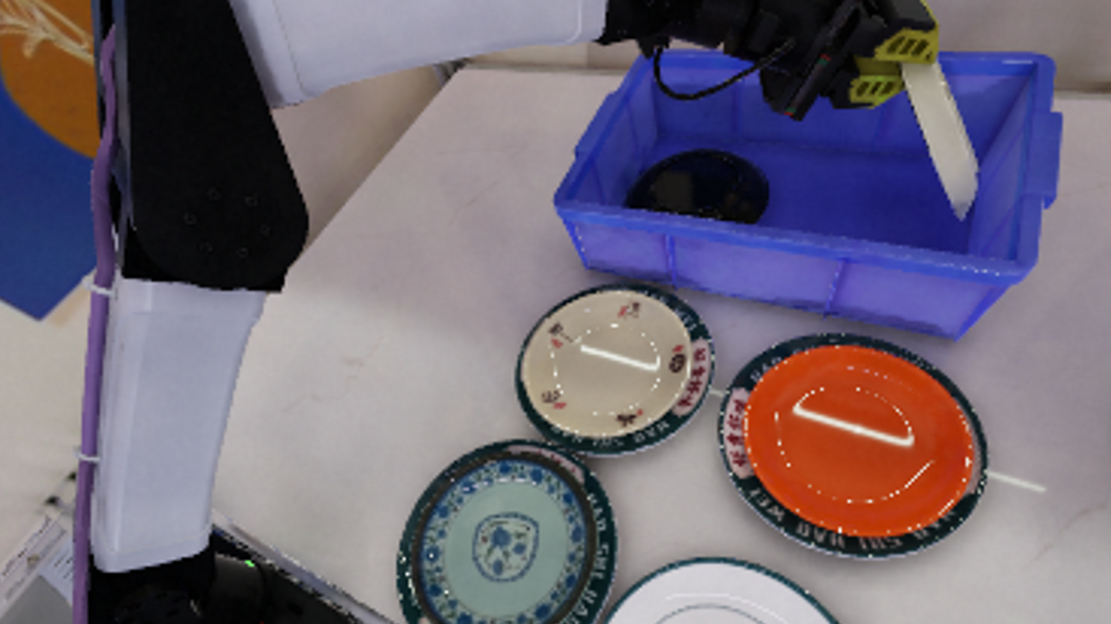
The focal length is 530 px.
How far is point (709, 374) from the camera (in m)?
0.445
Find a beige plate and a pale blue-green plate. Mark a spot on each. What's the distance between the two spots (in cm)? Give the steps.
Beige plate: pixel (631, 340), depth ≈ 49.0 cm
Pale blue-green plate: pixel (531, 513), depth ≈ 42.9 cm
Gap across the image ≈ 17.0 cm
Depth gap = 49.0 - 42.9 = 6.1 cm
Straight-line distance = sqrt(gap across the image^2 + depth gap^2) = sqrt(17.0^2 + 6.1^2) = 18.1 cm
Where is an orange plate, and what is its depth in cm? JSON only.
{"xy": [885, 455], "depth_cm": 38.7}
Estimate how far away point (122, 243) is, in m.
0.214
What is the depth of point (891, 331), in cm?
45.0
